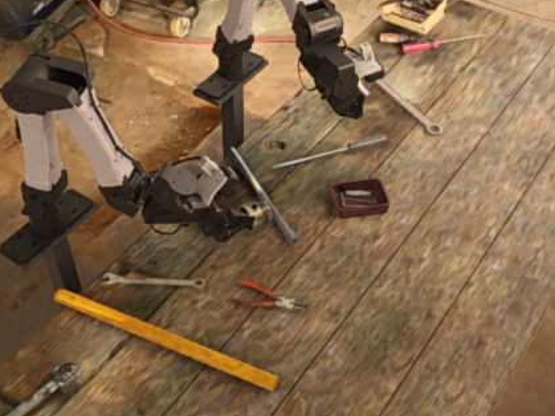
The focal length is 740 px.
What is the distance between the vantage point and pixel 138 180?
1323 mm

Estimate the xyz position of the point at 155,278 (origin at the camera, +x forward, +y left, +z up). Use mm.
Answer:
(1397, 232, -135)

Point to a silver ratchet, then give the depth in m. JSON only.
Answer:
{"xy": [69, 374], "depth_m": 1.209}

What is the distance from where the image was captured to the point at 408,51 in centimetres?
190.5

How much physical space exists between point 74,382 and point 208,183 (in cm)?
42.0

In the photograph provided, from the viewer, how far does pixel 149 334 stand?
1293 mm

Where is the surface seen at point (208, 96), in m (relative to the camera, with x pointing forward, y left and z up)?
(1.778, 0.167, 0.271)

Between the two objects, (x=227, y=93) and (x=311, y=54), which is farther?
(x=227, y=93)

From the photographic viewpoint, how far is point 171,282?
4.565ft

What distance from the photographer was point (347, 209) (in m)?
1.498

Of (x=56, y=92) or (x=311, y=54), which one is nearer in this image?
(x=56, y=92)

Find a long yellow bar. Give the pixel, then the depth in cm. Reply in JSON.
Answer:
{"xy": [178, 341], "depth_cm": 128.1}

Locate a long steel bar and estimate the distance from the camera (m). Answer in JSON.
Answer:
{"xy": [237, 158], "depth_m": 1.615}

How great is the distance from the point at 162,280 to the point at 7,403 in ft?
1.154

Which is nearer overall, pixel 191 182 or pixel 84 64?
pixel 84 64

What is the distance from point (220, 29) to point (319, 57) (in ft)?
1.385

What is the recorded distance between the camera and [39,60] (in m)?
1.195

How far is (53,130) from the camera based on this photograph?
1.280 meters

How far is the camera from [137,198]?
131.6cm

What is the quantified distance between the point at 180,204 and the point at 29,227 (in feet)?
1.283
